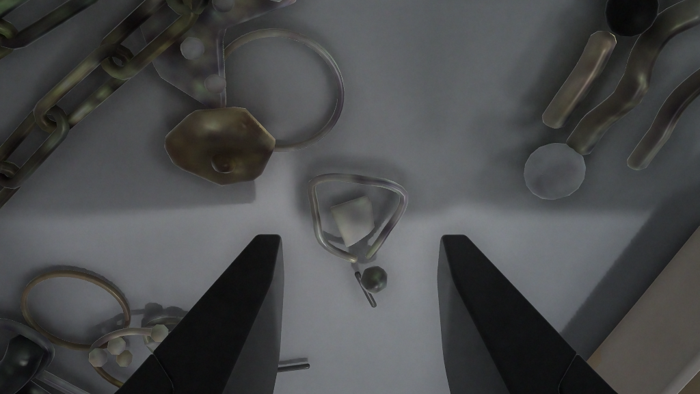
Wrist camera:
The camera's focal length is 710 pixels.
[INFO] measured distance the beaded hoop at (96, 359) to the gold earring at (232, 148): 6.2 centimeters
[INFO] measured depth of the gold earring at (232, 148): 11.8 centimeters
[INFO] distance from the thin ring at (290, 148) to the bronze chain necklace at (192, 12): 3.0 centimeters
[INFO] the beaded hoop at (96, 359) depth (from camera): 14.9 centimeters
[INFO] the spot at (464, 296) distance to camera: 10.0 centimeters
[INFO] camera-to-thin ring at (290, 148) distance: 12.5 centimeters
